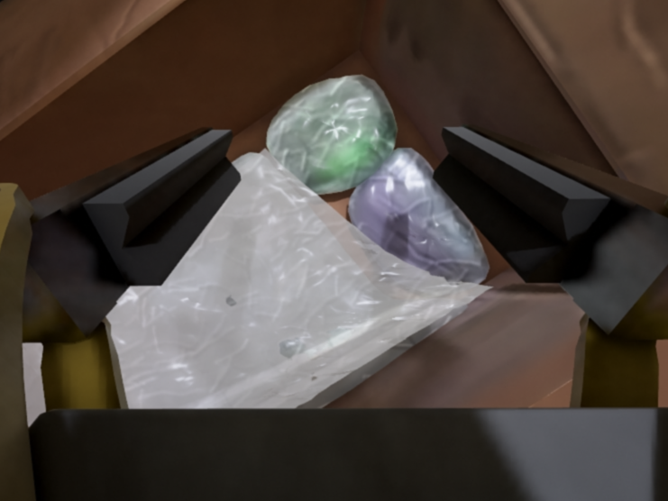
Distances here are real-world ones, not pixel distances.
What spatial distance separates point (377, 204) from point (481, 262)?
0.076 meters

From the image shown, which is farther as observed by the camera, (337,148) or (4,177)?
(337,148)

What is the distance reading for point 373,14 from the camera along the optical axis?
0.494 ft

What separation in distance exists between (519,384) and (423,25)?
0.160m

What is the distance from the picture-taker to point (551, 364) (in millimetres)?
111

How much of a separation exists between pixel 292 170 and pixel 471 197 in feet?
0.378

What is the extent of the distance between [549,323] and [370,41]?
185 millimetres

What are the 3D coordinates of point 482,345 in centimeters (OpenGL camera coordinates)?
(7.6, -4.8, -14.4)

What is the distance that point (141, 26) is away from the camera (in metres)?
0.093

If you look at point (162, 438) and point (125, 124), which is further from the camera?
point (125, 124)

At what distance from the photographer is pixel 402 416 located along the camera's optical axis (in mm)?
19

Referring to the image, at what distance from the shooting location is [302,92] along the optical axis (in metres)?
0.169

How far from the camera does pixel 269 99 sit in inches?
6.91

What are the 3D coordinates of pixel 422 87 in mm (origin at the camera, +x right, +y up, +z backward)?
(50, 92, -156)

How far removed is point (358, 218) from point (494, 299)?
98mm

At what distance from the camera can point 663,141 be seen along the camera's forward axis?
0.289 feet

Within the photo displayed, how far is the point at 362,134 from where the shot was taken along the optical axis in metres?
0.163

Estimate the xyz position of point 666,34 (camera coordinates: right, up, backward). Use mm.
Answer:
(93, 61, -79)

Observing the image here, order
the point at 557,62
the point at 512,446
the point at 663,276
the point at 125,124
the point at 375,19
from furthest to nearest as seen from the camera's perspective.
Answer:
the point at 375,19 > the point at 125,124 > the point at 557,62 > the point at 663,276 > the point at 512,446

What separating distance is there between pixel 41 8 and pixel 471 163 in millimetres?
190

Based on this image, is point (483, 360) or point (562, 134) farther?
point (483, 360)

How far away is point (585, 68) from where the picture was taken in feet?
0.294

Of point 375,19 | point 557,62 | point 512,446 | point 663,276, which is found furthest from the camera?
point 375,19
